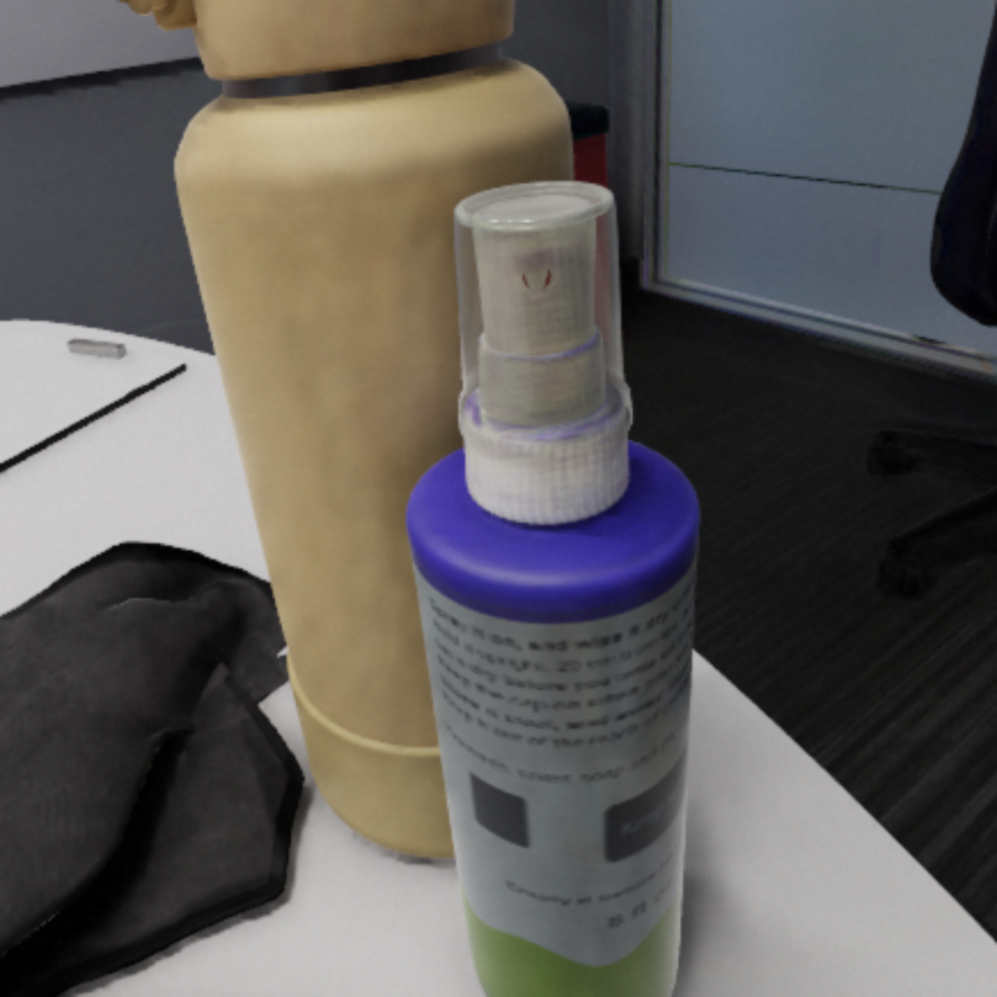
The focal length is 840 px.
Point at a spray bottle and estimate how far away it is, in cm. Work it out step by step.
Pixel: (544, 883)
Opposite edges: (440, 748), (689, 748)
Apparent span = 689 - 440 = 249 px
Physical span ≈ 4.7 cm
Distance = focal length * physical span / apparent span = 840 * 4.7 / 249 = 15.9 cm
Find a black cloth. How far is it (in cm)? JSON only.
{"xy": [8, 775], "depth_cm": 23.9}
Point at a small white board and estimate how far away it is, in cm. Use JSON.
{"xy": [12, 393], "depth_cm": 58.2}
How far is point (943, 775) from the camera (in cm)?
105.4
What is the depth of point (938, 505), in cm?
153.8
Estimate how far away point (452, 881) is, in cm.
23.3
